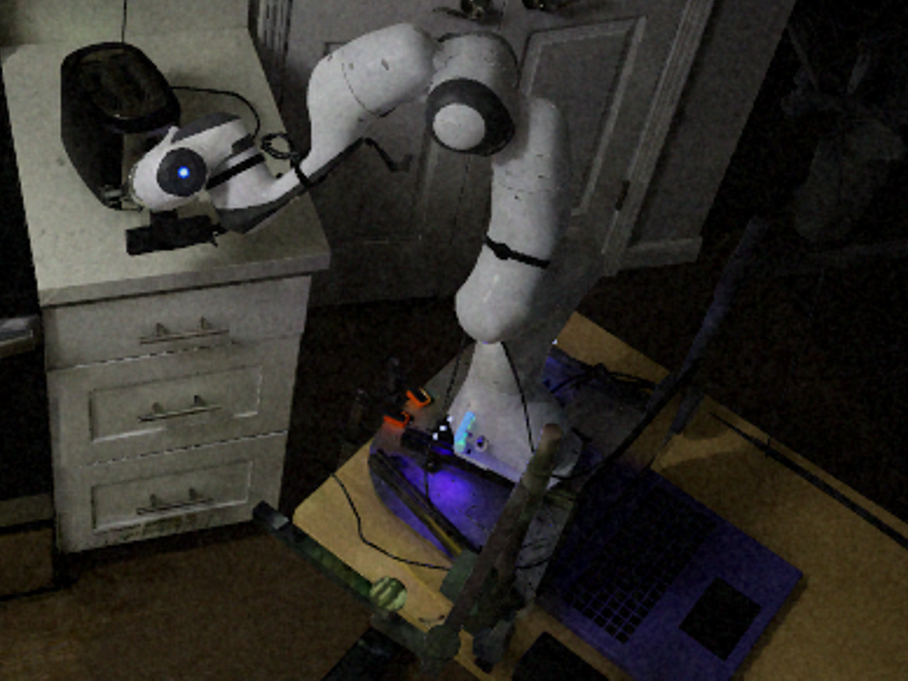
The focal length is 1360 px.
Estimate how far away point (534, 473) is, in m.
1.718
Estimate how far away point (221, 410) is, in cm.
253.9
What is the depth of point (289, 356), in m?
2.471
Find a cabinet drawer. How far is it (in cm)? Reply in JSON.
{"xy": [169, 410], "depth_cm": 249.3}
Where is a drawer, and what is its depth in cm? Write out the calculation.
Position in the image: (225, 487)
Opposite edges: (56, 512), (282, 473)
Span in pixels = √((282 - 56)² + (512 - 473)²) = 229 px
True span ≈ 44.8 cm
Depth = focal length × true span / span in pixels = 1360 × 44.8 / 229 = 266.1 cm
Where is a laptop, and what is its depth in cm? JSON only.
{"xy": [689, 565], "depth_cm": 209.3}
